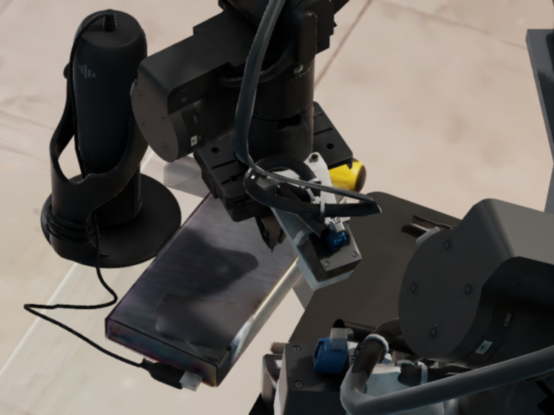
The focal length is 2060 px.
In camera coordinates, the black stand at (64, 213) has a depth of 1.6 metres.
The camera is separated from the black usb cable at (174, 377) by 1.5 metres.
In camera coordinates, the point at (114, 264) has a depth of 1.6 metres.
